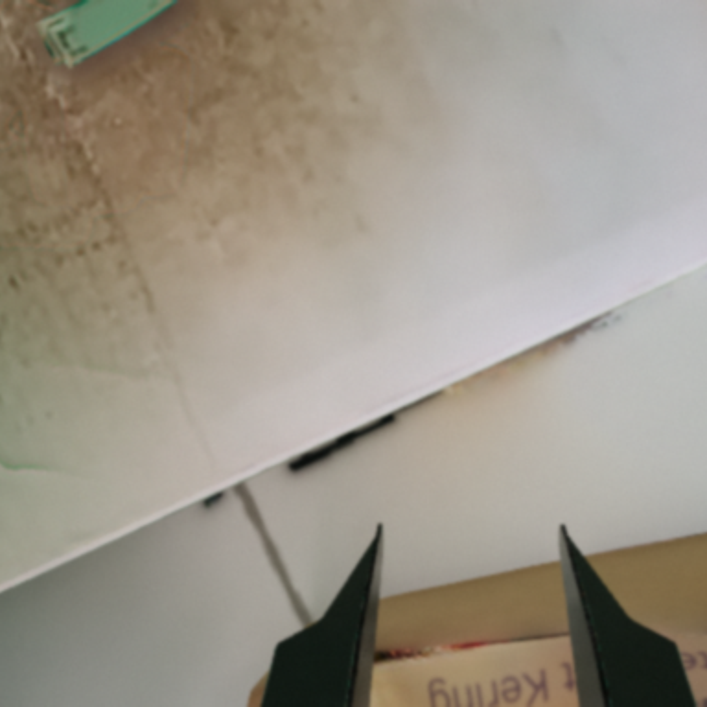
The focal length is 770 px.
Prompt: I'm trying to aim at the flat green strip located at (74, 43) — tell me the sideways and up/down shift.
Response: 91 millimetres left and 77 millimetres up should do it.

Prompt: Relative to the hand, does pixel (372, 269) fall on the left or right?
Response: Left!

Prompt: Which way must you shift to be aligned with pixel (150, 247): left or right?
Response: Left for pixel (150, 247).

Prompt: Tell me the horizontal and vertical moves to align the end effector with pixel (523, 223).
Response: The move is 13 millimetres right and 40 millimetres up.

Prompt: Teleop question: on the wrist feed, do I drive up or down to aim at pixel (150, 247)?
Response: Move the hand up.

